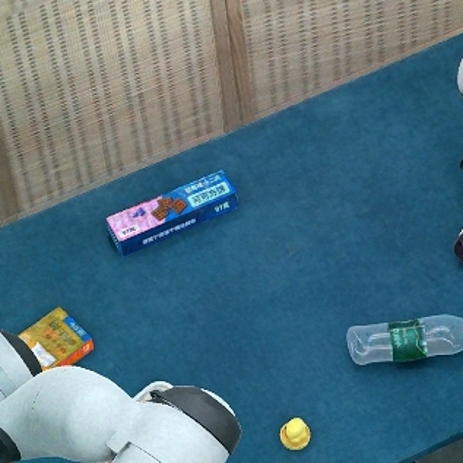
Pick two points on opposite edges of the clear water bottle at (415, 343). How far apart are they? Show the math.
True size ≈ 6.2 cm
Edge pixels: (412, 320), (417, 358)
Size in the image = √((417 − 412)² + (358 − 320)²) = 38 px
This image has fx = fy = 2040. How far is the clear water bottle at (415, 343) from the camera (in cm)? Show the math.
Distance = focal length × true size / size in the image = 2040 × 6.2 / 38 = 332.8 cm
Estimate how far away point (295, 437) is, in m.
3.157
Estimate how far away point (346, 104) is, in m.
3.554
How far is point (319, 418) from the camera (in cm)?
320.1
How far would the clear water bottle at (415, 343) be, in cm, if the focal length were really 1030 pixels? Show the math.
Distance = focal length × true size / size in the image = 1030 × 6.2 / 38 = 168.1 cm
